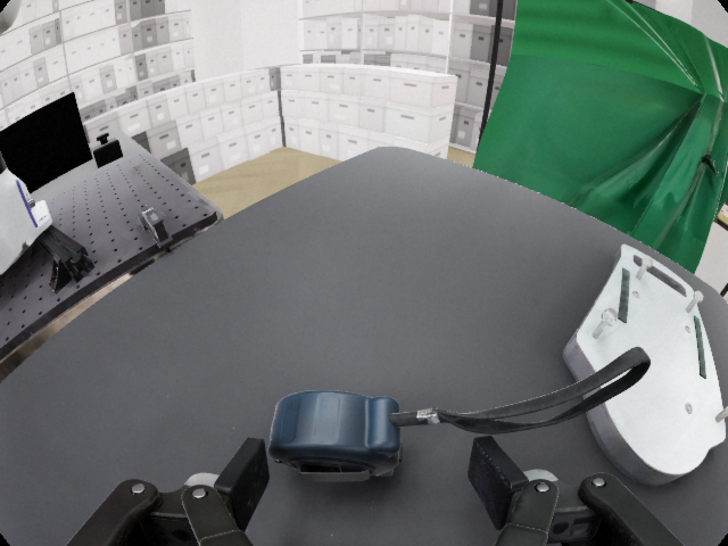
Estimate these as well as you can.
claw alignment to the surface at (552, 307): right: 16.5 centimetres; up: 4.8 centimetres
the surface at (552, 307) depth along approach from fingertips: 11.7 centimetres
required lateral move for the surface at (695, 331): right
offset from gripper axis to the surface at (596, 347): right: 16.9 centimetres; up: 2.3 centimetres
